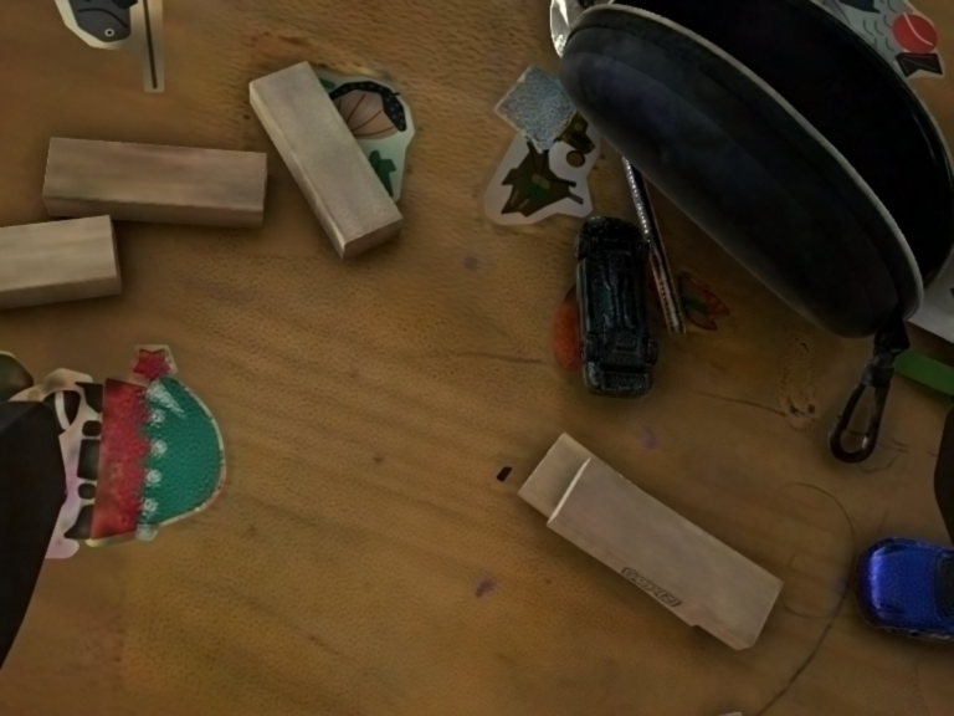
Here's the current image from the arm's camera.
**Question:** how far point x=384, y=215 from gripper fingers
**Answer:** Approx. 299mm.

**Question:** Which direction, left or right, aligns the end effector with the black glasses case at pixel x=830, y=118?
**Answer:** Right.

**Question:** Which way is the spoon at pixel x=668, y=292, left or right of the gripper jaws?
**Answer:** Right.

